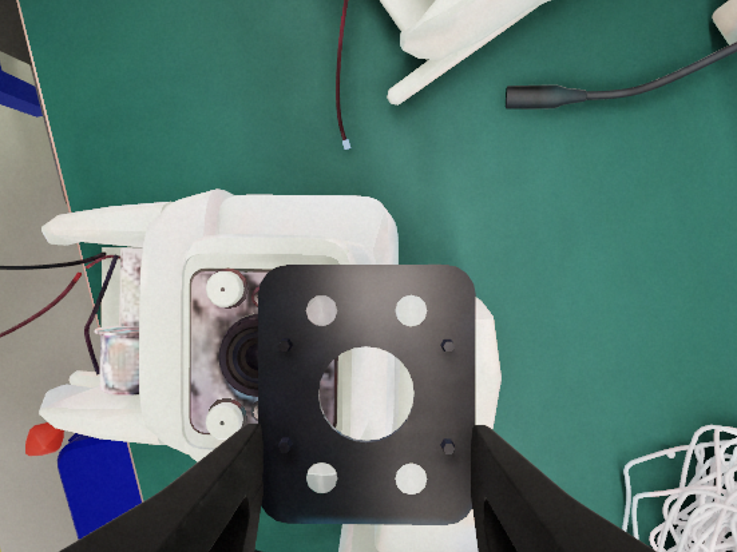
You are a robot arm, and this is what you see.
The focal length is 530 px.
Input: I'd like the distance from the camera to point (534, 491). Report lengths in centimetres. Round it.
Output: 8 cm.
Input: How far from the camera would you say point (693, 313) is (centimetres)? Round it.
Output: 25 cm.
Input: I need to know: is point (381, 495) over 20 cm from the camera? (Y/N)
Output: N.
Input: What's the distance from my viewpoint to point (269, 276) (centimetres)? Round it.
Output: 11 cm.
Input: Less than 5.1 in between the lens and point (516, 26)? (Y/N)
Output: N.
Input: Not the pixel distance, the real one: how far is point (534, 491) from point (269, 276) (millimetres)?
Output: 64 mm.
